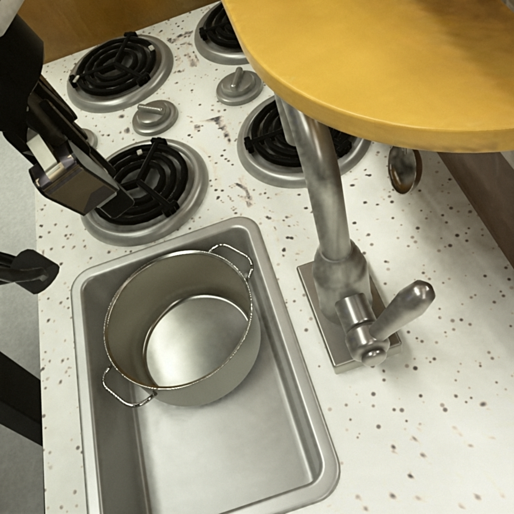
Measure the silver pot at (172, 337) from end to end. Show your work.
Actual size ≈ 13.2 cm
Edges: (104, 326), (259, 324)
Apparent size = sqrt((259 - 104)^2 + (326 - 324)^2) = 155 px
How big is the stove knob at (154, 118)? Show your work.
Actual size ≈ 5.3 cm
Edges: (131, 123), (178, 113)
Apparent size = sqrt((178 - 131)^2 + (123 - 113)^2) = 48 px
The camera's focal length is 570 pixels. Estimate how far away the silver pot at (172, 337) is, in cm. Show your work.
Depth = focal length * actual size / apparent size = 570 * 13.2 / 155 = 48.5 cm
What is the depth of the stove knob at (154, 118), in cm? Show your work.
Depth = focal length * actual size / apparent size = 570 * 5.3 / 48 = 62.9 cm
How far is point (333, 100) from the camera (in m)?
0.222
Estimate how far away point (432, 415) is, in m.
0.389
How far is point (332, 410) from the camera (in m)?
0.406
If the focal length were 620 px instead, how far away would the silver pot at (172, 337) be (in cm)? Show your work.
Depth = focal length * actual size / apparent size = 620 * 13.2 / 155 = 52.8 cm
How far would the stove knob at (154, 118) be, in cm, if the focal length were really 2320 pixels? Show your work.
Depth = focal length * actual size / apparent size = 2320 * 5.3 / 48 = 256.2 cm
